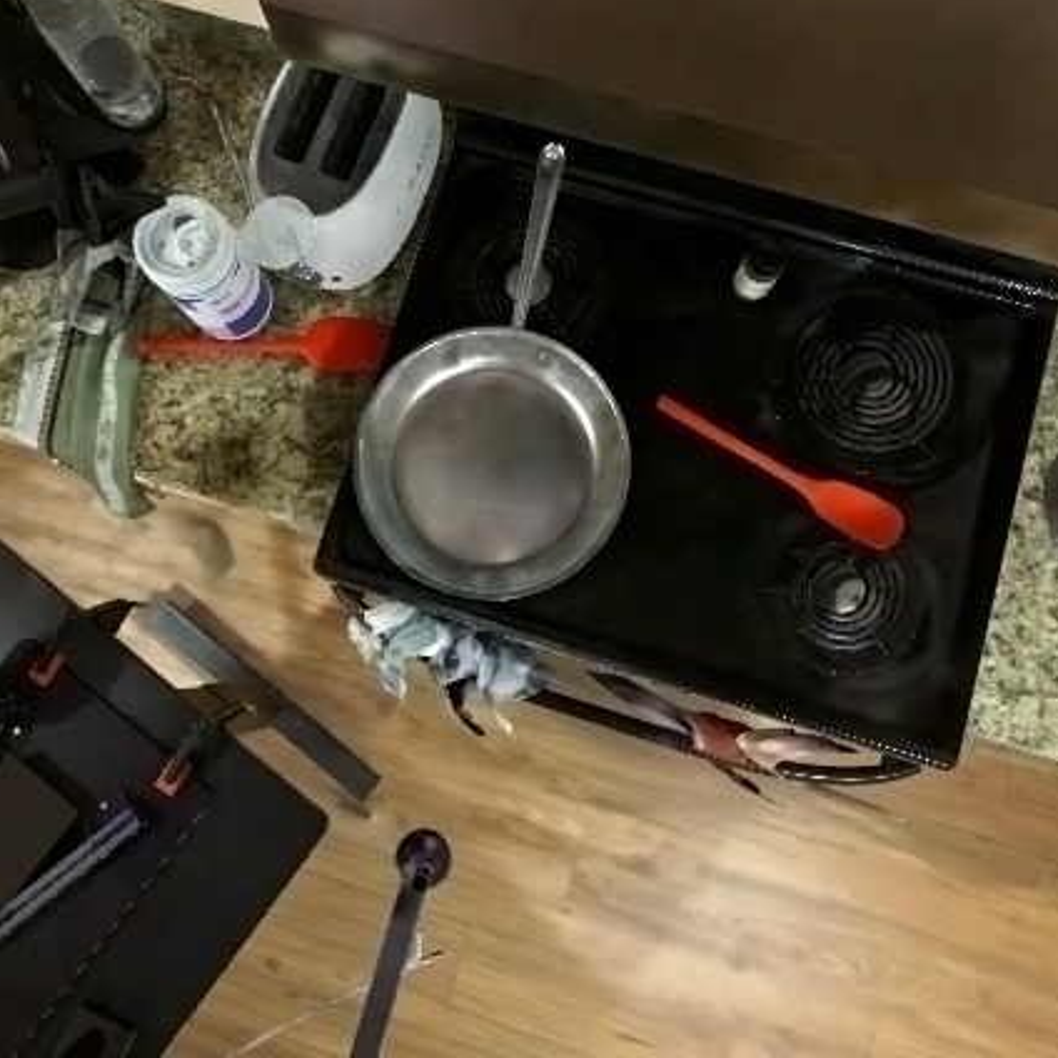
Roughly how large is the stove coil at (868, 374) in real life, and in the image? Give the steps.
Real span: about 18.4 cm
Opposite edges: (798, 343), (945, 409)
Span in pixels = sqrt((945 - 798)^2 + (409 - 343)^2) = 161 px
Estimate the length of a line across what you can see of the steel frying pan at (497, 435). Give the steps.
Real span: about 26.0 cm
Opposite edges: (446, 333), (630, 463)
Span in pixels = sqrt((630 - 446)^2 + (463 - 333)^2) = 225 px
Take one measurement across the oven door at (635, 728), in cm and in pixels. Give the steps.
Real span: about 74.1 cm
Opposite edges: (354, 642), (875, 803)
Span in pixels = sqrt((875 - 354)^2 + (803 - 642)^2) = 545 px
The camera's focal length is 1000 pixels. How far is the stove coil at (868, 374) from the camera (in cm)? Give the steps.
Distance = focal length * real span / span in pixels = 1000 * 18.4 / 161 = 114.3 cm
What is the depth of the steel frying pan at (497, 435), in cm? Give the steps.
Distance = focal length * real span / span in pixels = 1000 * 26.0 / 225 = 115.6 cm
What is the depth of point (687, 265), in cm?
122.7
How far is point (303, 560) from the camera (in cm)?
209.4
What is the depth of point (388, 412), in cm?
117.8
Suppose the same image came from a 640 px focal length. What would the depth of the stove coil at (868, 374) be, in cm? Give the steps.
Distance = focal length * real span / span in pixels = 640 * 18.4 / 161 = 73.1 cm
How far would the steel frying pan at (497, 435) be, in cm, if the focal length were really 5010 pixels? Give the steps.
Distance = focal length * real span / span in pixels = 5010 * 26.0 / 225 = 578.9 cm
